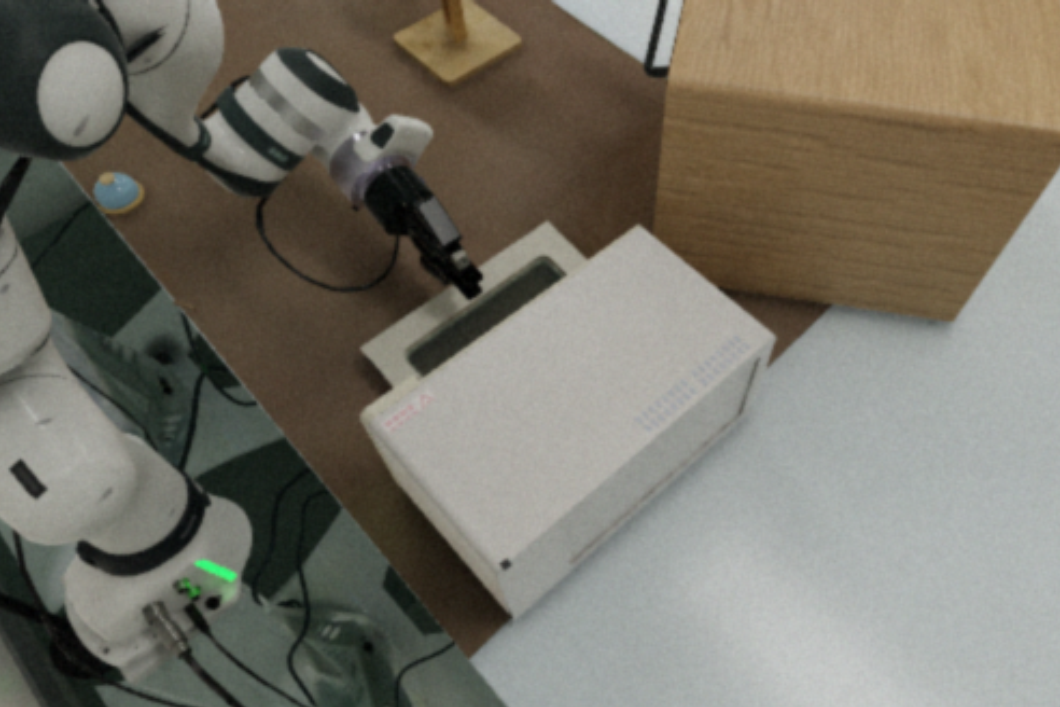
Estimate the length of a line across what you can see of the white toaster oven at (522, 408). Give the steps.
Real size ≈ 37.7 cm
Endpoints: (415, 503), (687, 265)
Apparent size = √((687 - 415)² + (503 - 265)²) = 361 px
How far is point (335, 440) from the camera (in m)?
0.951
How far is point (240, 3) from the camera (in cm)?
137.7
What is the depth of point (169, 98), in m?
0.695
